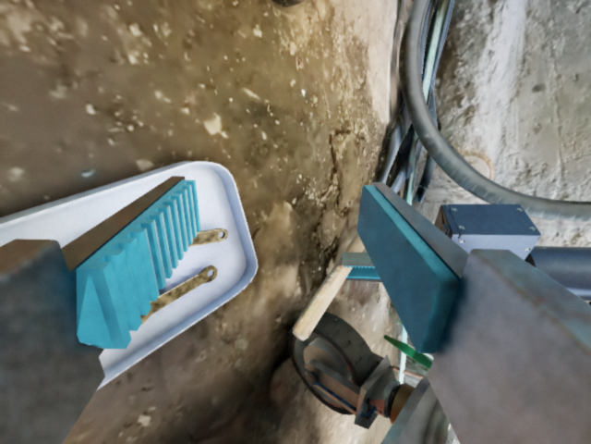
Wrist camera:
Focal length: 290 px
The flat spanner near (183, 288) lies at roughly 338 mm from the camera.
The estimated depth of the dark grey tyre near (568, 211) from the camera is 542 mm.
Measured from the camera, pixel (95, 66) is 266 mm away.
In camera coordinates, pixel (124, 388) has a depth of 329 mm.
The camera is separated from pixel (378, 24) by 583 mm.
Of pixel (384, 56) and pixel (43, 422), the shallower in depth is pixel (43, 422).
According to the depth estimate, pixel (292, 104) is 449 mm from the camera.
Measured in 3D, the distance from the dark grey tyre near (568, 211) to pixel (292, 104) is 556 mm.
